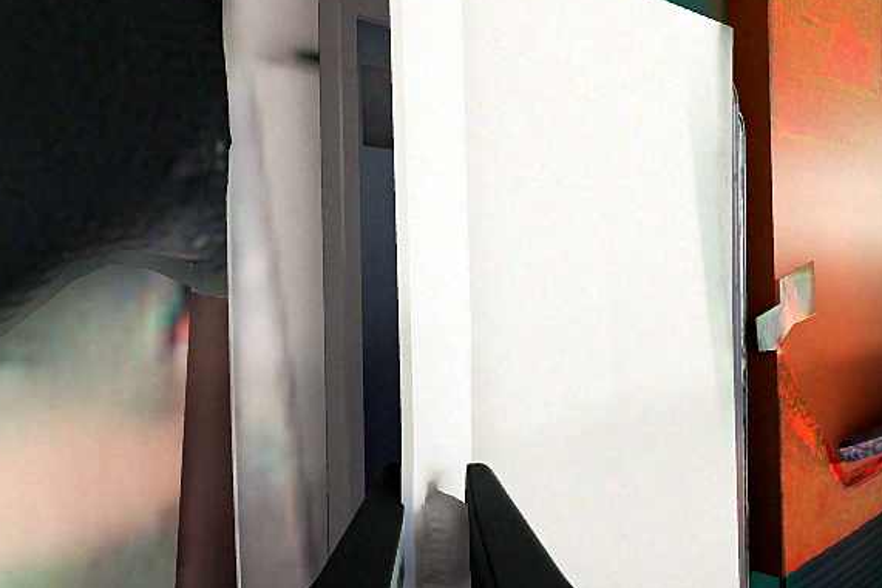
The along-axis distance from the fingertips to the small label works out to seventeen centimetres.
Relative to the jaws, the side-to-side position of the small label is fourteen centimetres to the right.
